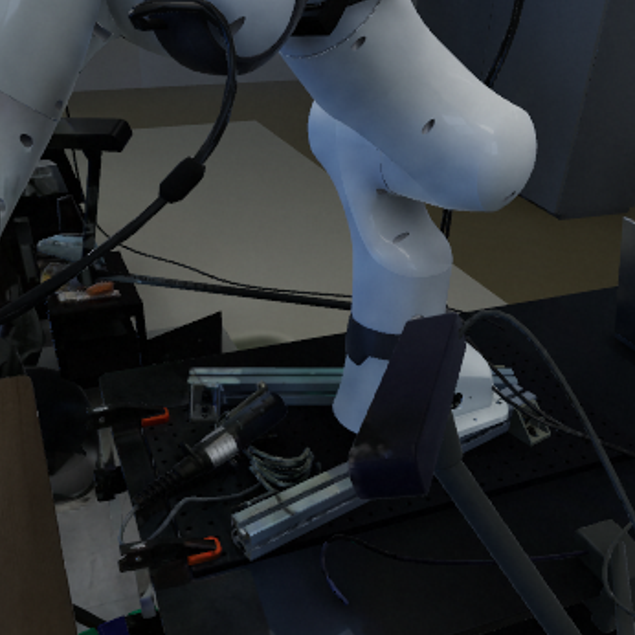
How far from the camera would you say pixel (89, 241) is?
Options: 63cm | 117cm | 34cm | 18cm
117cm
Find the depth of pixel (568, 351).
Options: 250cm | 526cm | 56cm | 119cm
119cm
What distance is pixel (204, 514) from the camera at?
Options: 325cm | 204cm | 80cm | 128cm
80cm
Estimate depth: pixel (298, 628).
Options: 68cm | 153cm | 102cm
68cm
